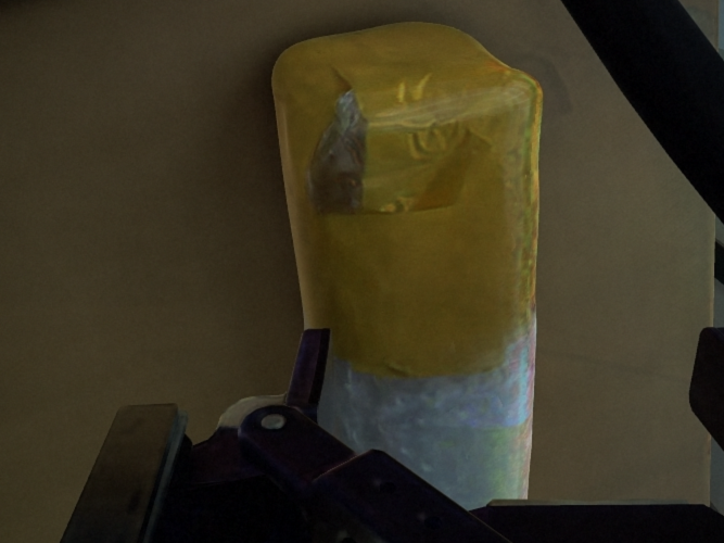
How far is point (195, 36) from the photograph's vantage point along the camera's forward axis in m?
0.186

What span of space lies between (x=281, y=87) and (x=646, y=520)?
0.129 m

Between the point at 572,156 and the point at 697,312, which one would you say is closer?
the point at 572,156

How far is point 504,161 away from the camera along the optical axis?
158 millimetres

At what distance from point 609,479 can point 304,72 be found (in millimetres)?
278

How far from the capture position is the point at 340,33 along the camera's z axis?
19.4 cm

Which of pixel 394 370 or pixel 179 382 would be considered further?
pixel 179 382

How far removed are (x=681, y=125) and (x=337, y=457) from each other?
0.078 m

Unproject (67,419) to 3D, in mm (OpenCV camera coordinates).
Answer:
(-106, 54, 245)

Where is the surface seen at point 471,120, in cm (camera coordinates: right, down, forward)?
(2.5, -3.4, 15.0)

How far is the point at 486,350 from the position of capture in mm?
188

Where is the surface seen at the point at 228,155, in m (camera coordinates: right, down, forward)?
(-0.041, -0.035, 0.206)

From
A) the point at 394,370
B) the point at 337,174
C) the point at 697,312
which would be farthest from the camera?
the point at 697,312

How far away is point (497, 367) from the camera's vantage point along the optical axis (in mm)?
192

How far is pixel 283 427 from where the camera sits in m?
0.112

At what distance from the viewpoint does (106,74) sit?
0.186m

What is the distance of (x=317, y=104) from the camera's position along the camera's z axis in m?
0.154

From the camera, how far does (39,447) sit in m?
0.249

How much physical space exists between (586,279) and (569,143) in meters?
0.062

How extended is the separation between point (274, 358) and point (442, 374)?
0.084 meters

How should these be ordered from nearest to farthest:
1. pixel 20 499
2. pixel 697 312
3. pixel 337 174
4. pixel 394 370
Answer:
pixel 337 174
pixel 394 370
pixel 20 499
pixel 697 312

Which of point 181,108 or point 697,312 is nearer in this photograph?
point 181,108

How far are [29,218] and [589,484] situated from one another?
11.34 inches
